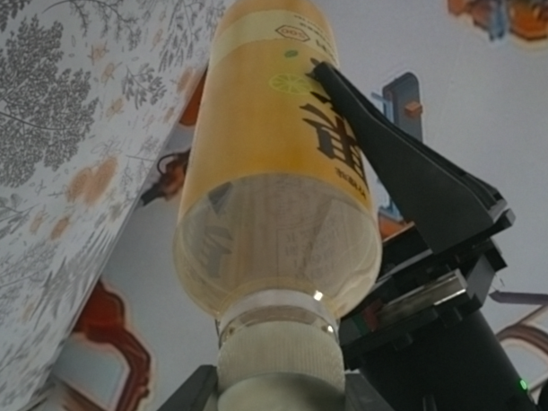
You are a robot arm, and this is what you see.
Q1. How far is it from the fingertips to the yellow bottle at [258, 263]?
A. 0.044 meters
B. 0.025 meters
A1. B. 0.025 meters

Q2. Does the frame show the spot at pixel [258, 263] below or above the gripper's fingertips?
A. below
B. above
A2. B. above

